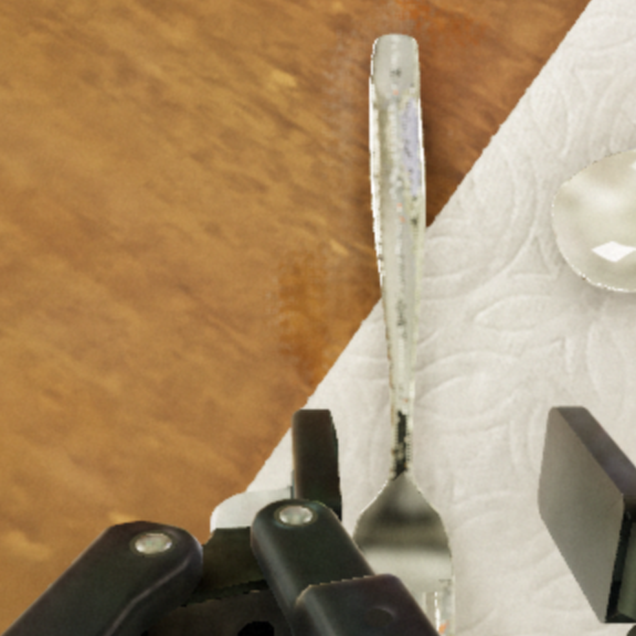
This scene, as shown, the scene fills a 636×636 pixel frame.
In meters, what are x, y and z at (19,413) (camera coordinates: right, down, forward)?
(-0.077, 0.025, 0.242)

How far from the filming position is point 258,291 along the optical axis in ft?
0.83

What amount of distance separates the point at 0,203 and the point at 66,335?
1.61 inches

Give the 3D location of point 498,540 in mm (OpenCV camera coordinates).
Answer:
(46, 57, 234)

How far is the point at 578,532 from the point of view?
0.494 feet

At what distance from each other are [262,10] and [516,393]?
0.420 ft

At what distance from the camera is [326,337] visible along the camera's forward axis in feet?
0.82

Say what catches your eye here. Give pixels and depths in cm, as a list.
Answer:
- spoon (624, 238): 25.0 cm
- silver fork (384, 534): 23.2 cm

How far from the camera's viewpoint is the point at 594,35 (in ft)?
0.90

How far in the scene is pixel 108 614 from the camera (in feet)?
0.33

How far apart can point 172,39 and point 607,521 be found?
7.49 inches

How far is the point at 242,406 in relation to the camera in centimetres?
24.4

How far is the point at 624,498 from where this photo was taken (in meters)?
0.13

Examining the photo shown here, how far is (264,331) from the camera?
9.83 inches
